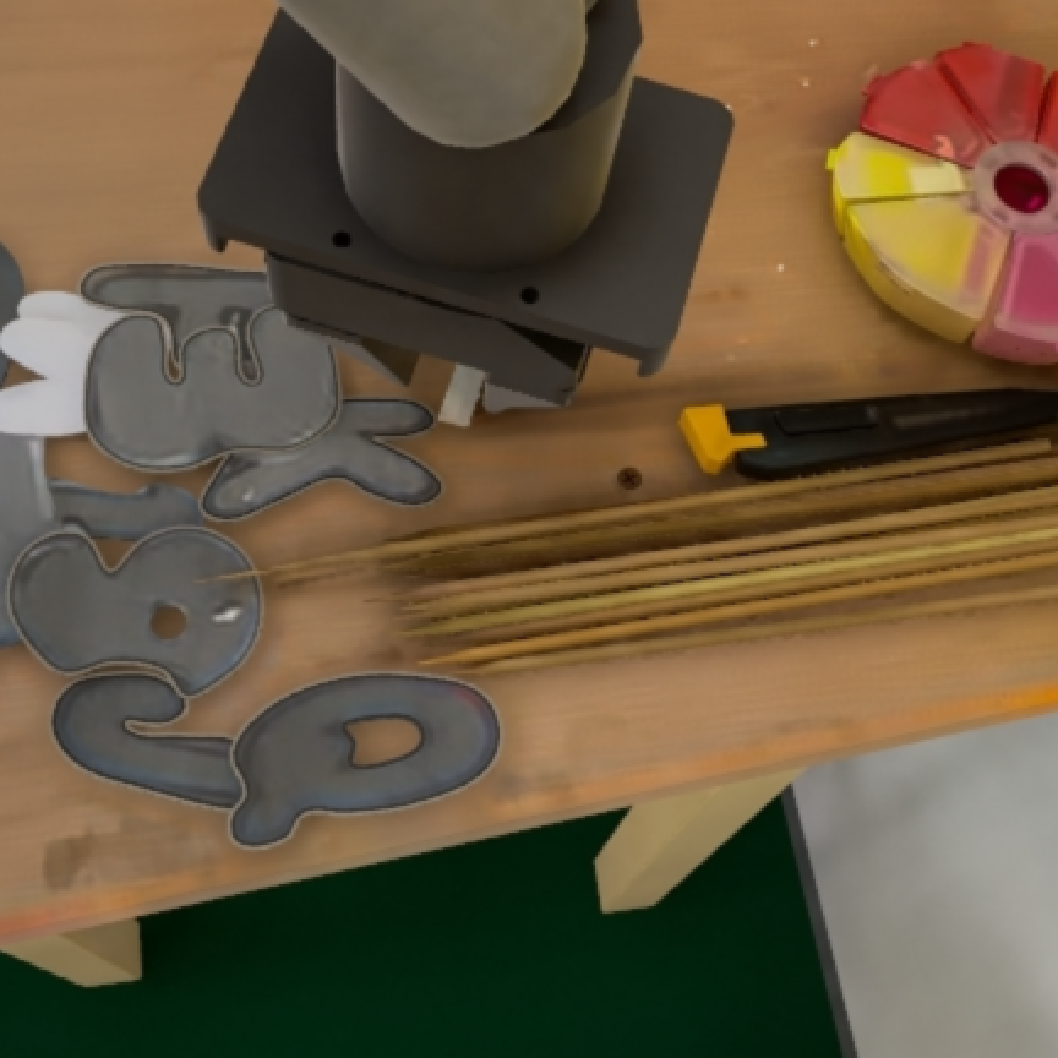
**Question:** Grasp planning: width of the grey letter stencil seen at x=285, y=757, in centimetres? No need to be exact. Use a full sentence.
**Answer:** The width across the grey letter stencil seen at x=285, y=757 works out to 4 cm.

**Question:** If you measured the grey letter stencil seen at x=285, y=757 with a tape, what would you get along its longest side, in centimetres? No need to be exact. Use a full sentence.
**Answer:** Taking its longest dimension, the grey letter stencil seen at x=285, y=757 measures about 7 cm.

